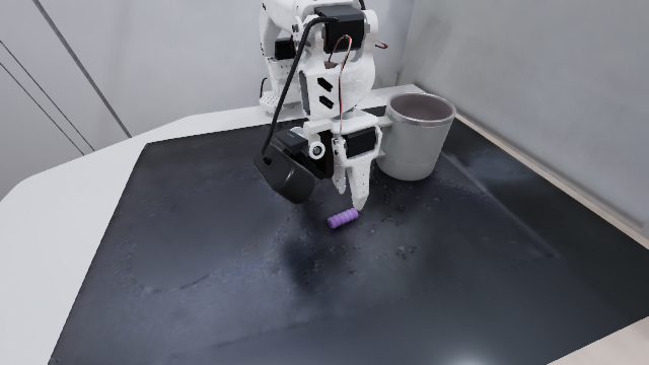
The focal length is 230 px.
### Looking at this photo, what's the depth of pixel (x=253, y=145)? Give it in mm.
413 millimeters

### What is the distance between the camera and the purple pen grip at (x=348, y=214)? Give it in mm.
283 millimeters

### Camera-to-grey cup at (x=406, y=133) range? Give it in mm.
294 millimeters

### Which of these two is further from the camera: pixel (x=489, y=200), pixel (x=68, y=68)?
pixel (x=68, y=68)

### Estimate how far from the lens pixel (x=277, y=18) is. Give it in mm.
228 millimeters

